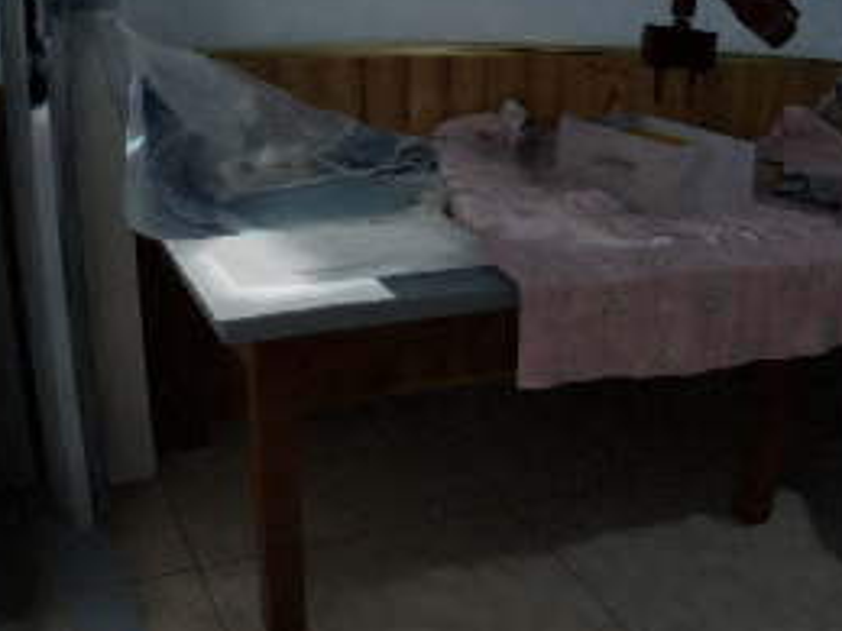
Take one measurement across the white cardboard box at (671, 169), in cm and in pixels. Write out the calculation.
Physical size ≈ 38.1 cm
Edge pixels: (557, 139), (751, 190)
Size in the image = √((751 - 557)² + (190 - 139)²) = 201 px
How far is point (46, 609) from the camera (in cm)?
166.0
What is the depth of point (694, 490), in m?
2.069
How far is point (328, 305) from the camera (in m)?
1.360
